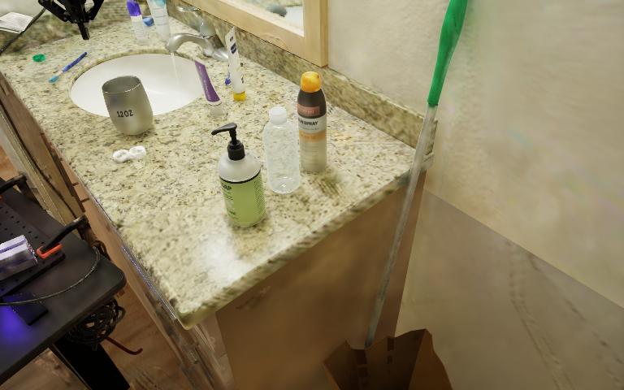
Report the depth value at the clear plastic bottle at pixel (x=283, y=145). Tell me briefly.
Roughly 72.0 cm from the viewpoint.
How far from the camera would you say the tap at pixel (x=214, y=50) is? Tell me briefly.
About 123.6 cm from the camera.
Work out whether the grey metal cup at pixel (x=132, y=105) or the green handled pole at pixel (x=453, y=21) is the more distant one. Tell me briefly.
The grey metal cup.
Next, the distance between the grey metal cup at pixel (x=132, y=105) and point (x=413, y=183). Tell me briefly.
Looks like 59.4 cm.
